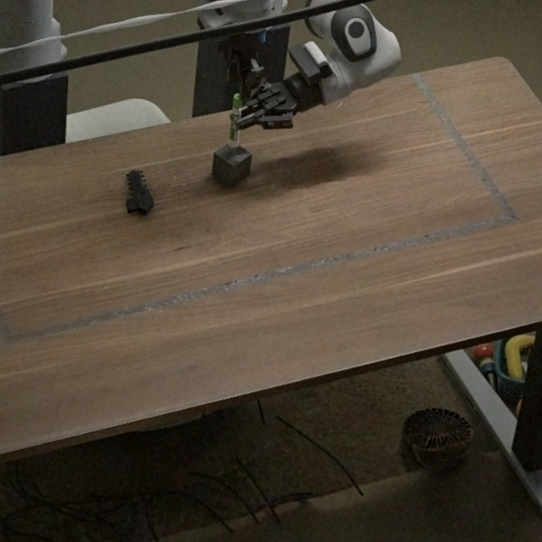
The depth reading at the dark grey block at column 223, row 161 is 4.49 meters.
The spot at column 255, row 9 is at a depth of 4.21 meters.
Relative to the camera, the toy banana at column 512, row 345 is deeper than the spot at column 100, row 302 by 1.11 meters.
